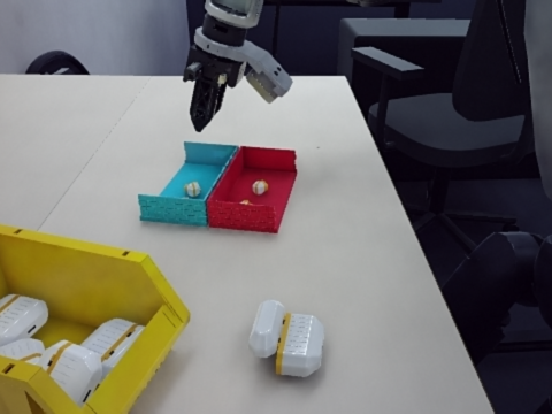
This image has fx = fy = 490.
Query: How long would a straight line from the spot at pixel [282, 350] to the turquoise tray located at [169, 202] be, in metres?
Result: Roughly 0.235 m.
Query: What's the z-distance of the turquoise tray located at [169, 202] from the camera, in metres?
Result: Roughly 0.531 m.
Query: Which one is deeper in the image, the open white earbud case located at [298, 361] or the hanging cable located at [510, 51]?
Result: The hanging cable.
